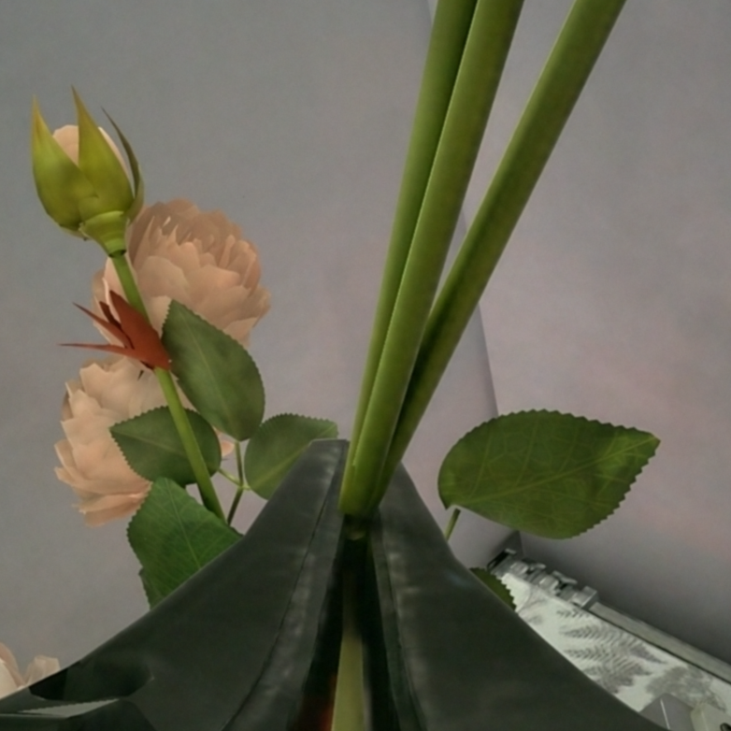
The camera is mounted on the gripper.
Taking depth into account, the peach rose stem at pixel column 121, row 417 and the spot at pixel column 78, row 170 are 73 millimeters apart.
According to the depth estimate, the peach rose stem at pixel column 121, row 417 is 284 millimeters from the camera.
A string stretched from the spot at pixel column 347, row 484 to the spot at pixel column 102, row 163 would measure 152 millimeters.
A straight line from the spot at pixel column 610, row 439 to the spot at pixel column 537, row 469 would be 14 millimeters long.
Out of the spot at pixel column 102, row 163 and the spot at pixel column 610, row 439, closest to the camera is the spot at pixel column 610, row 439.
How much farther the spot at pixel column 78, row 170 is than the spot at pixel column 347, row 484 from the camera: 125 millimeters.
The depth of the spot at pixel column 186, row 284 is 261 millimeters.
